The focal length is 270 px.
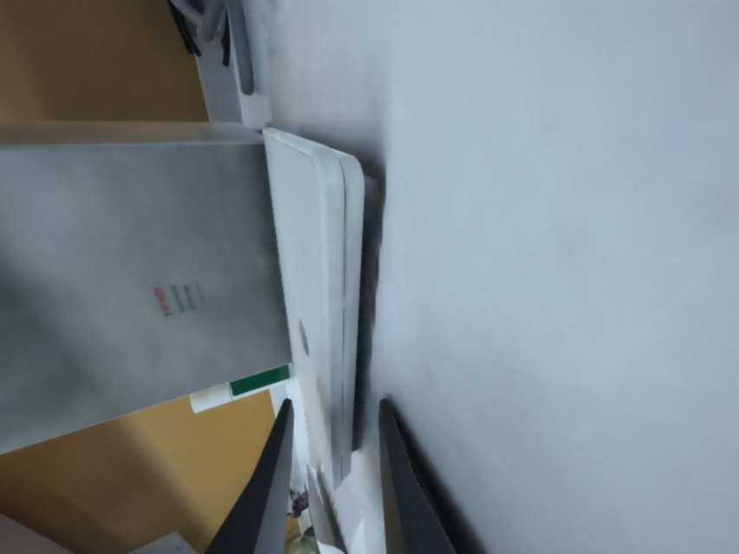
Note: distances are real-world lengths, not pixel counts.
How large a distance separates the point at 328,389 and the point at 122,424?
2.728 feet

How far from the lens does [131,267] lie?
0.132 meters

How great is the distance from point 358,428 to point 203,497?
1.170 metres

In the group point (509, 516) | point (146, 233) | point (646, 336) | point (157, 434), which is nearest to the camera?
point (646, 336)

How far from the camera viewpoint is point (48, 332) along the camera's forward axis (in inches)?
5.01

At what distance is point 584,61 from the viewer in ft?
0.118

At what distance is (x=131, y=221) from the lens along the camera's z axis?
0.122 m

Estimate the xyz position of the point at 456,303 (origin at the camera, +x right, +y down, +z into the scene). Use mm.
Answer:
(20, 6, 65)

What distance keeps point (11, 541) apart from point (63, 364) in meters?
1.001

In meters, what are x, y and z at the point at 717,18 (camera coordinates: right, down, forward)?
(0.031, -0.024, 0.027)

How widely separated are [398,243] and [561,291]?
4.5cm

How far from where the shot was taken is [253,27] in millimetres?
202

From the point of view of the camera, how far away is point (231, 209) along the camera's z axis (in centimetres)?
14.2

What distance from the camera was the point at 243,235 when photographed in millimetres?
152

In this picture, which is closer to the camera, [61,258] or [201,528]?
[61,258]

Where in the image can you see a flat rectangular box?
(307, 222)

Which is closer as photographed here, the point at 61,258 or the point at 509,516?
the point at 509,516

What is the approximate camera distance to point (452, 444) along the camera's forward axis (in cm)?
7.8
